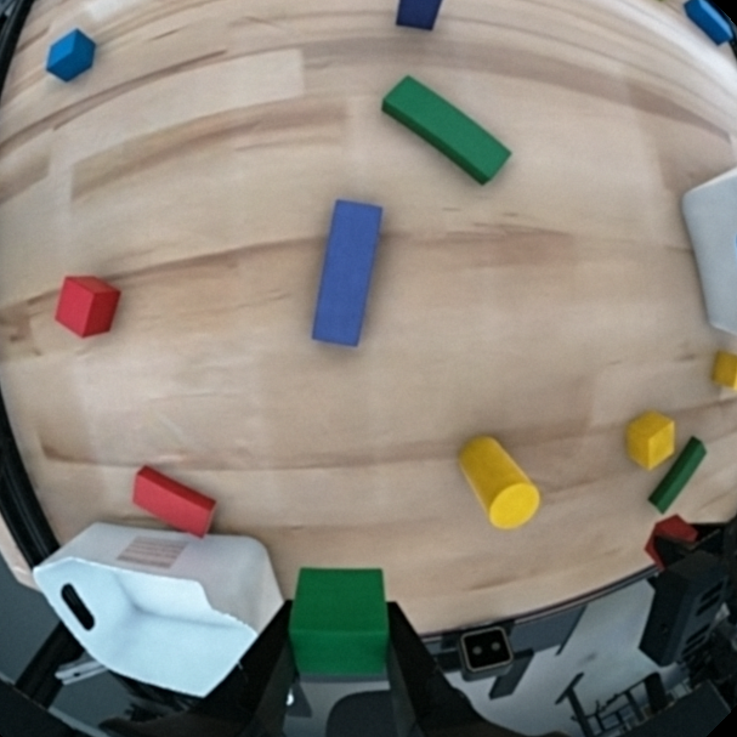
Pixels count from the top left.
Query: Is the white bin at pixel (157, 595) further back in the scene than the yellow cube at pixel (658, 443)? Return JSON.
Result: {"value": true}
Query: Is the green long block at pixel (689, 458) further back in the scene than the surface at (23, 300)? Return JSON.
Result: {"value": true}
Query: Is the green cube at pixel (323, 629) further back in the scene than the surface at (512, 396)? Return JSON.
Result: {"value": false}
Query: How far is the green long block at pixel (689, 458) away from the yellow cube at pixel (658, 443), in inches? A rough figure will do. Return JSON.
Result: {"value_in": 3}
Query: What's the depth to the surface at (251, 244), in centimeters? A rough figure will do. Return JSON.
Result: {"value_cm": 18}
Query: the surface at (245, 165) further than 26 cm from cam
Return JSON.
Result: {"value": false}
